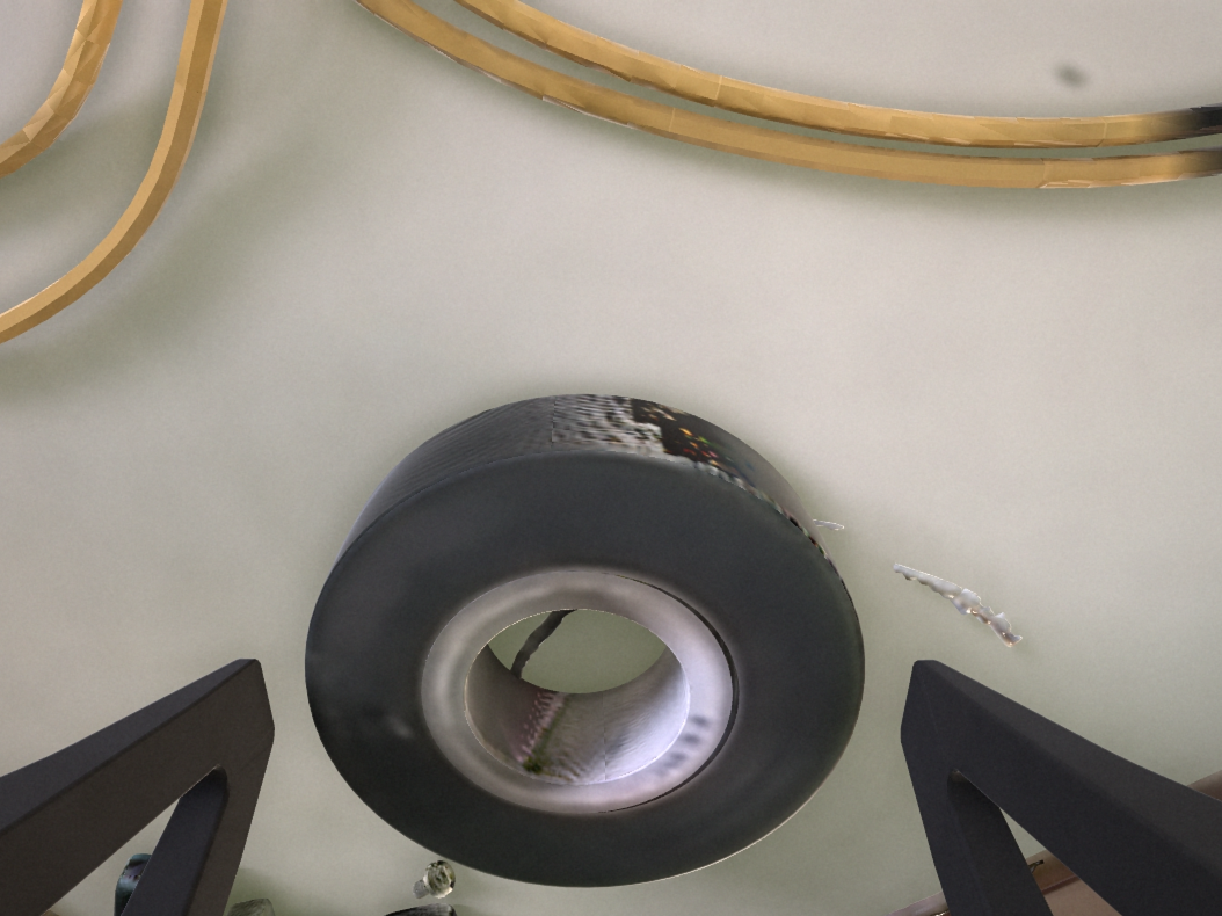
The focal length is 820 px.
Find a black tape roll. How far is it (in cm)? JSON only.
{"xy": [714, 515], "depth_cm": 10.0}
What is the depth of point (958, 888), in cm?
9.9
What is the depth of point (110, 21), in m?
0.089
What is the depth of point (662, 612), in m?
0.106
